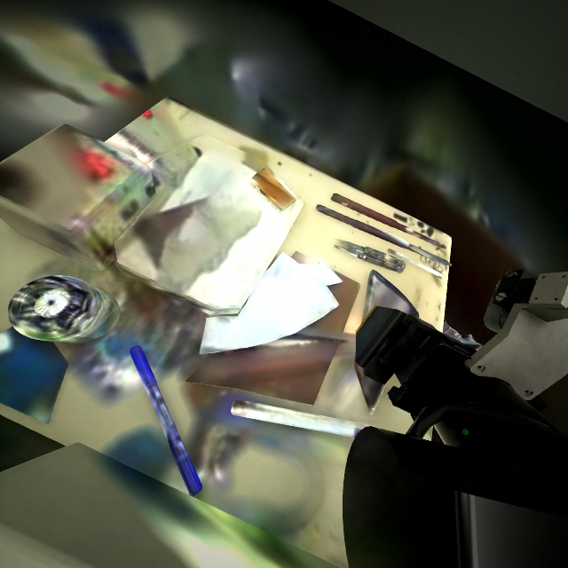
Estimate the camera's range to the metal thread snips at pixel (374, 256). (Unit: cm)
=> 35.9 cm
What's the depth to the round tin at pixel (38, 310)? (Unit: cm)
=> 20.6 cm
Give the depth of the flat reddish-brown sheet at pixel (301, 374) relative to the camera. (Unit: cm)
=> 26.7 cm
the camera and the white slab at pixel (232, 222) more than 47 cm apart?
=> no
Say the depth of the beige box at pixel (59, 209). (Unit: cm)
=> 21.9 cm
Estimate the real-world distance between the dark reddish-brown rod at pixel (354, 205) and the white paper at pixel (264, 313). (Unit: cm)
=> 24.3 cm
